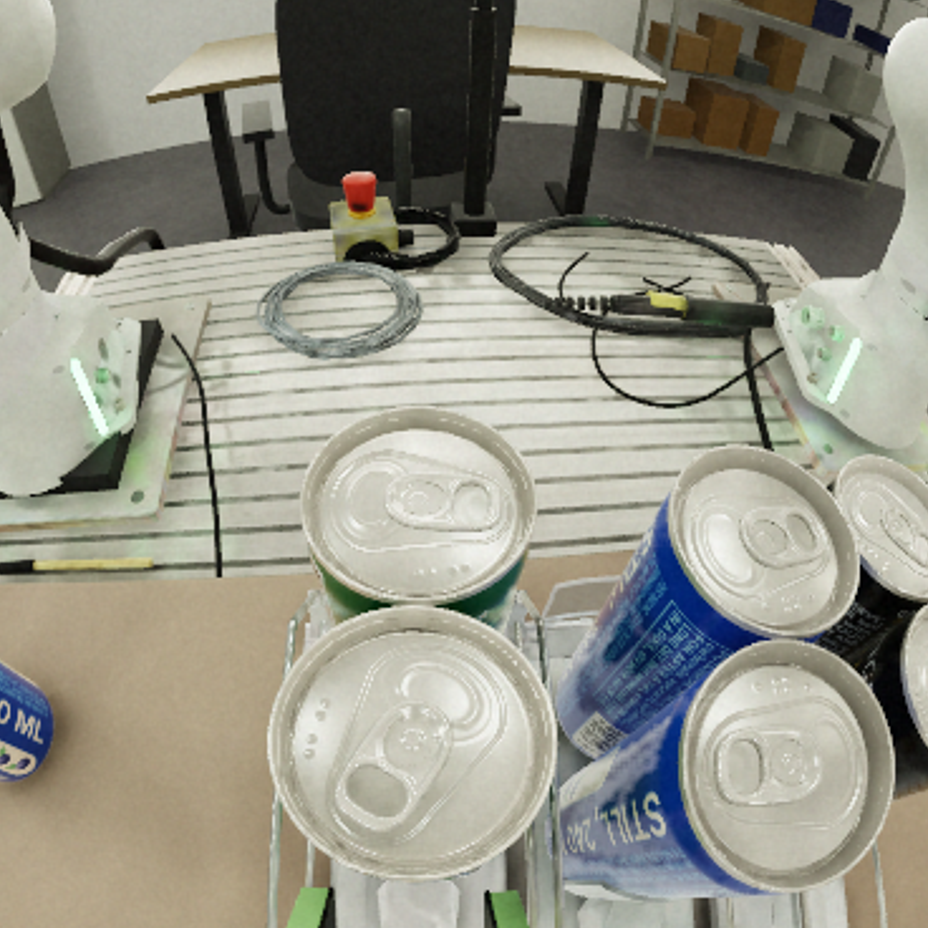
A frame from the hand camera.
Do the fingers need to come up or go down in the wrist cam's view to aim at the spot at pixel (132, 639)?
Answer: up
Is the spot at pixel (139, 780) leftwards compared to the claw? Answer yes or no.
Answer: yes
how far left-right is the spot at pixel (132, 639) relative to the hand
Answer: left by 13.2 centimeters
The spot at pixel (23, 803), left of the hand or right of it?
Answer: left
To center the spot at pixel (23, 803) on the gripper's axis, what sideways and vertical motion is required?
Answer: left by 17.5 centimeters, down by 2.3 centimeters
